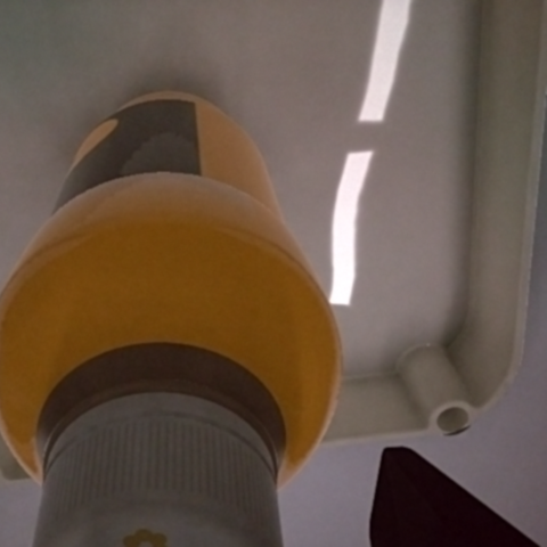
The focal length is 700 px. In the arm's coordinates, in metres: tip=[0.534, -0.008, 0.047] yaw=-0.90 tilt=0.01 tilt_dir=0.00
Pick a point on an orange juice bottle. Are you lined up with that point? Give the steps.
Orange juice bottle: pixel (169, 203)
Where the gripper would land: (168, 128)
Error right in the picture ≈ 0.002 m
Error up in the picture ≈ 0.020 m (measured in the arm's xy plane; from this camera angle, the point appears below the landing spot)
Picture right, in the arm's axes = (cos(yaw), sin(yaw)) = (cos(-0.90), sin(-0.90)) = (0.622, -0.783)
Picture up, in the arm's axes = (-sin(yaw), cos(yaw)) = (0.783, 0.622)
Move = error right × picture right + error up × picture up = 0.002 × (0.622, -0.783) + 0.020 × (0.783, 0.622) = (0.017, 0.011) m
New position = tip + move = (0.534, -0.008) + (0.017, 0.011) = (0.551, 0.003) m
Distance to move = √(0.017² + 0.011²) = 0.02025 m
Lined up (within 0.02 m)? 0.02025 ≥ 0.02, so no
